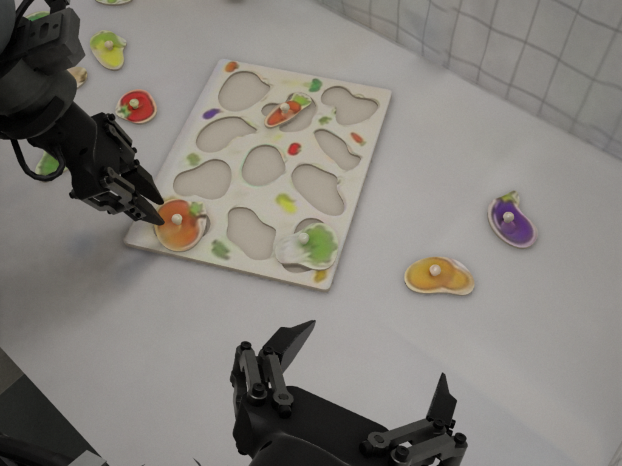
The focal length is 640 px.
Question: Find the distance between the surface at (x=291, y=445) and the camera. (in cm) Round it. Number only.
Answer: 29

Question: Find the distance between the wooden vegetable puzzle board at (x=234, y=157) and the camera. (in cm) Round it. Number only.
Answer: 76

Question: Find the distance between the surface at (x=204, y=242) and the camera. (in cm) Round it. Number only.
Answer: 70

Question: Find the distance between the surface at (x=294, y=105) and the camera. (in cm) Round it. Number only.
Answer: 80

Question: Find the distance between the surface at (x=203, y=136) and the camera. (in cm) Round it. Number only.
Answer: 79

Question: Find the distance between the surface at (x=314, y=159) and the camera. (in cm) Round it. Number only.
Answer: 76

